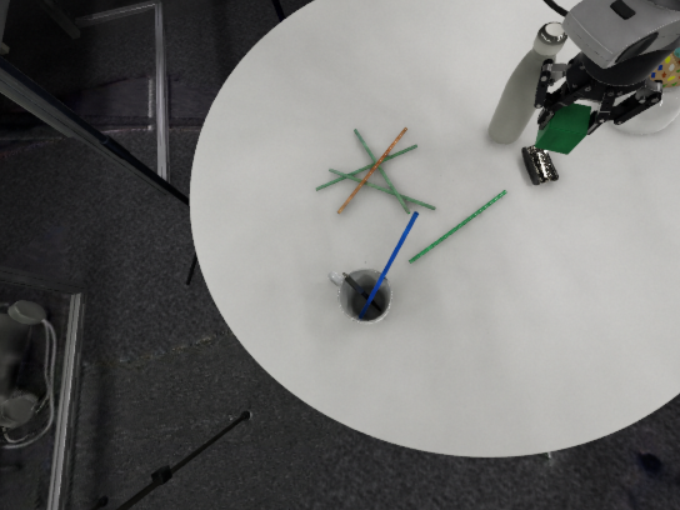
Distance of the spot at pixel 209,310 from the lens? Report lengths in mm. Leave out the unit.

1487

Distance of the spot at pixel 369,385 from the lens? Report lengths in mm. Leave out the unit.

616

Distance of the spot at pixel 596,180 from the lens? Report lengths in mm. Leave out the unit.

654

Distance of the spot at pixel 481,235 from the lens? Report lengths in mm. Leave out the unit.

659

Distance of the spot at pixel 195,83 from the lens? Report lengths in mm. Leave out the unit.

1878

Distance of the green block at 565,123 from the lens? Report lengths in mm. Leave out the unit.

443

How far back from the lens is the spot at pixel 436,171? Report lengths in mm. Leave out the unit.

712

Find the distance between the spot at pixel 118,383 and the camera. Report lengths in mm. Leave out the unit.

1460

